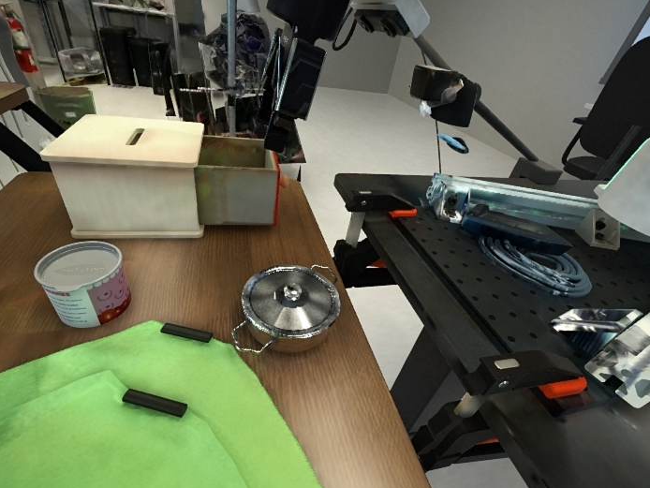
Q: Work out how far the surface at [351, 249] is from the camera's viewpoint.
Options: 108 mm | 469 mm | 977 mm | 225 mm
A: 469 mm
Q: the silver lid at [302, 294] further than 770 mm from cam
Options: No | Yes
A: No
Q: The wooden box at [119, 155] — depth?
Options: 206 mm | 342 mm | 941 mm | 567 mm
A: 342 mm
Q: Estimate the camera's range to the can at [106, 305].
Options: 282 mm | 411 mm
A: 282 mm
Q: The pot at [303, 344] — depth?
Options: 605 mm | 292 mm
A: 292 mm
